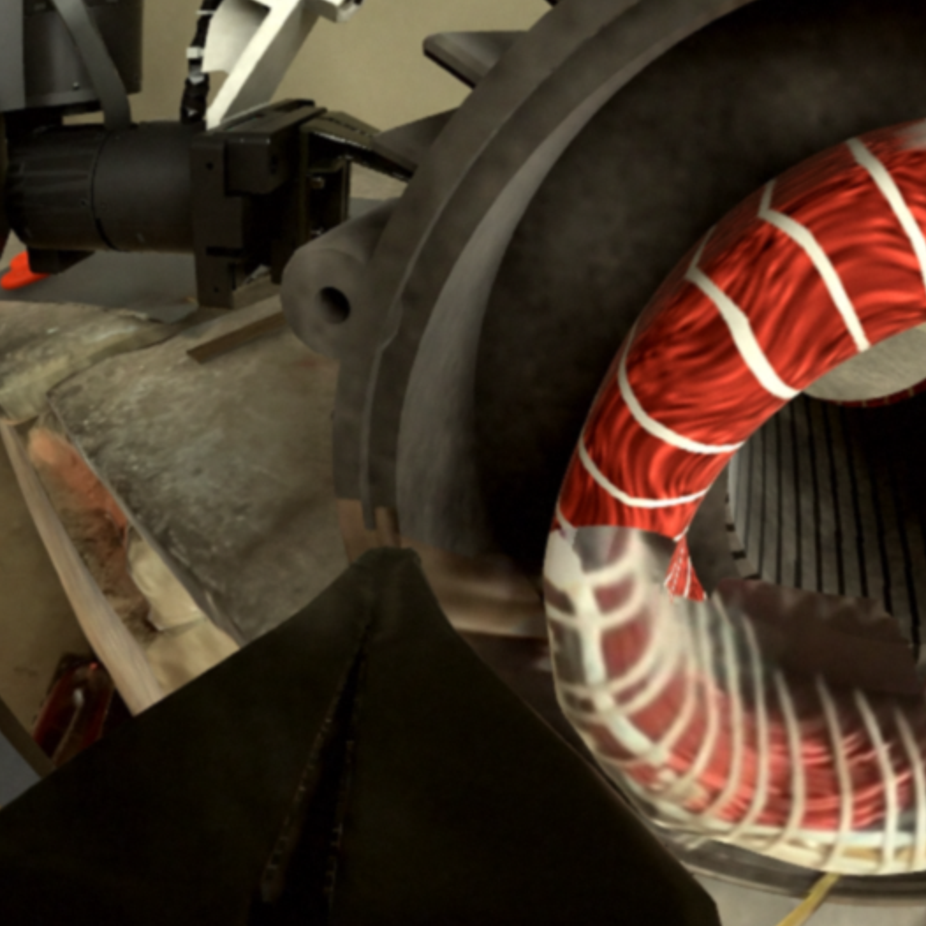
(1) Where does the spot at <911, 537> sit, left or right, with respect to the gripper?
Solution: right
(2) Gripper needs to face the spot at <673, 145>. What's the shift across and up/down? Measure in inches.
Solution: right 1.8, up 2.5
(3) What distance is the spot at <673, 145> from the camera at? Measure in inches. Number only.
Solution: 4.0
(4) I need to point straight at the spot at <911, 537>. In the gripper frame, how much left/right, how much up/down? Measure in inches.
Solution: right 5.6, down 1.2
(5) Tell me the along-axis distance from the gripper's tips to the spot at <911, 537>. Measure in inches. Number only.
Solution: 2.2
